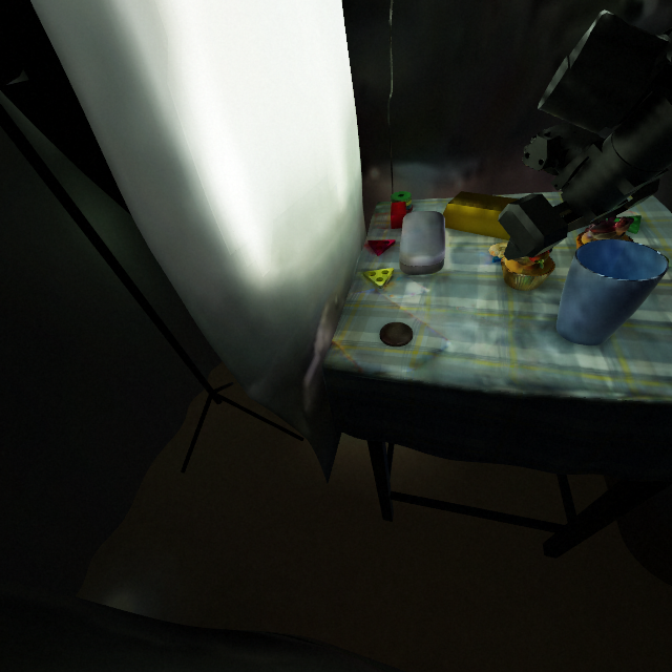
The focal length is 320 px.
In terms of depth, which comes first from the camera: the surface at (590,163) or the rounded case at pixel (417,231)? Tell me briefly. The surface at (590,163), it seems.
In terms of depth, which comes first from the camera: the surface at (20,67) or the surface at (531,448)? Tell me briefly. The surface at (531,448), it seems.
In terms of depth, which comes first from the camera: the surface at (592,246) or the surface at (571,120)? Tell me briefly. The surface at (571,120), it seems.
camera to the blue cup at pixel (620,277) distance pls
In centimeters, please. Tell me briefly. Somewhere near 37.0 cm.
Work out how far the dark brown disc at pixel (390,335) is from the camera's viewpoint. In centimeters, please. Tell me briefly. 44.6 cm or so.
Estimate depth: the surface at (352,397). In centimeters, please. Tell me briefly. Somewhere near 46.1 cm.
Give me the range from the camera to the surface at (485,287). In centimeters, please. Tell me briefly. I'd say 48.9 cm.
